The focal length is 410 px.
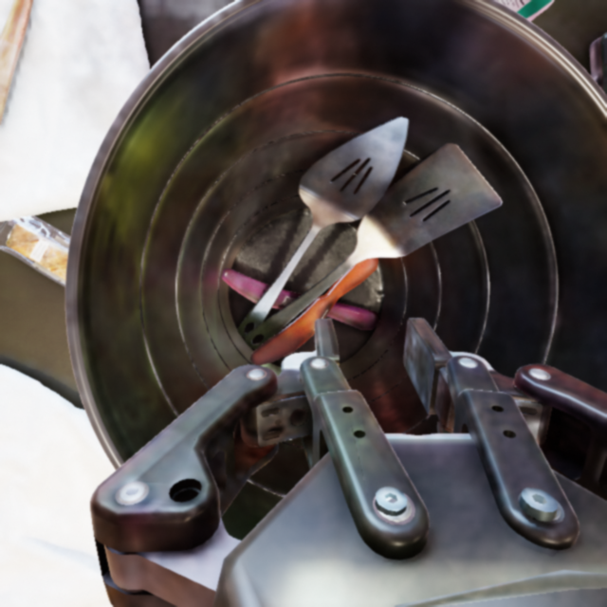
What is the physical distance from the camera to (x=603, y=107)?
191 mm

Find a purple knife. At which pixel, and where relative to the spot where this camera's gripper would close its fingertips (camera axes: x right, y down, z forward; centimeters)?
(358, 321), offset (3.3, 0.4, 27.1)

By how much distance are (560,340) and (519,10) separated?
30.2 centimetres

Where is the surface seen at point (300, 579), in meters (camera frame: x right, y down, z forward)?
(-0.001, 0.042, 0.063)

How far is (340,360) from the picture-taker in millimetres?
456

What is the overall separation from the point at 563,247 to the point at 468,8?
14.2cm

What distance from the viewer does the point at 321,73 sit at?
0.223 m

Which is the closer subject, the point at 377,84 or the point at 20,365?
the point at 377,84

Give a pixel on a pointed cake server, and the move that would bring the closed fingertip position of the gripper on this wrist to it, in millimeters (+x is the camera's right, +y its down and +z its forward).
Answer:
(328, 211), offset (-6, -91, 174)

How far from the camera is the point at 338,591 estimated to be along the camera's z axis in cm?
6.1

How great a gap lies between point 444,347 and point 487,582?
85 mm

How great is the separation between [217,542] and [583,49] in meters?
0.637

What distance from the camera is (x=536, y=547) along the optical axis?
0.067 m

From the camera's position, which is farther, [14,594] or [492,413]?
[14,594]

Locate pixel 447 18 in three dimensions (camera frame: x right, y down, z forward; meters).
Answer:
(0.065, -0.129, 0.186)

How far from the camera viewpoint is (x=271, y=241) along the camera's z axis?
17.24 inches

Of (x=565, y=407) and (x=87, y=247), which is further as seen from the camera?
(x=87, y=247)

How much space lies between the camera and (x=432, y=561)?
0.214 ft

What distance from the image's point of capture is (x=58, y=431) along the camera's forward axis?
1.279 ft

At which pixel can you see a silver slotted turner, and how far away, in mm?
(388, 216), 336 mm
